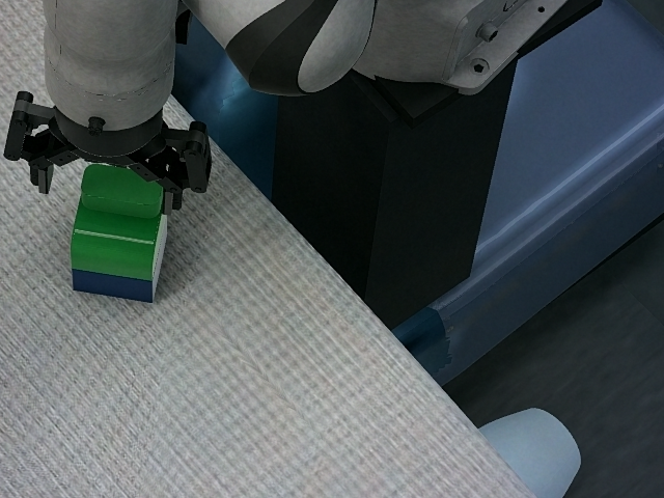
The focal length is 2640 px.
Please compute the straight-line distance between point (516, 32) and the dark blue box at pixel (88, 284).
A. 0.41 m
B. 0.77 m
A. 0.41 m
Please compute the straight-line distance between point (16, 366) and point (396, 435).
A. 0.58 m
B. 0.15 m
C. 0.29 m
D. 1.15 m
C. 0.29 m
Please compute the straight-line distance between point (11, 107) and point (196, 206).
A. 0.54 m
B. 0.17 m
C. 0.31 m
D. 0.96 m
B. 0.17 m
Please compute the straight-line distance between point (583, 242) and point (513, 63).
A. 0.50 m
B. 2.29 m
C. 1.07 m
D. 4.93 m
A. 0.50 m
